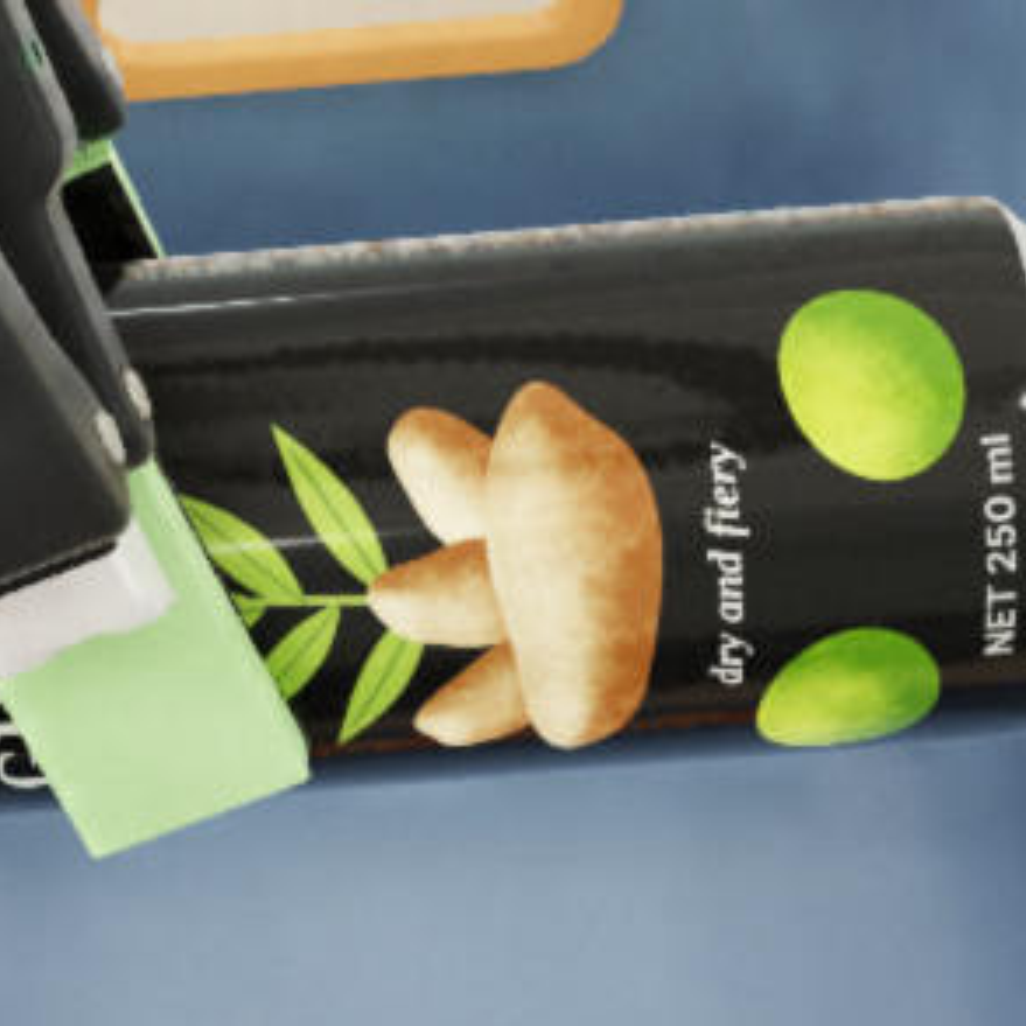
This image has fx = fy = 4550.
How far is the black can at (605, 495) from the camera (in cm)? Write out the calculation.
True span: about 5.1 cm
Endpoints: (584, 224), (627, 766)
Span in pixels = sqrt((627 - 584)^2 + (766 - 224)^2) = 544 px
Distance = focal length * true span / span in pixels = 4550 * 5.1 / 544 = 42.7 cm
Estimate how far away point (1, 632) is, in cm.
38.9
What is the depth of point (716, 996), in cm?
59.3
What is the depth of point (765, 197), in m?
0.67
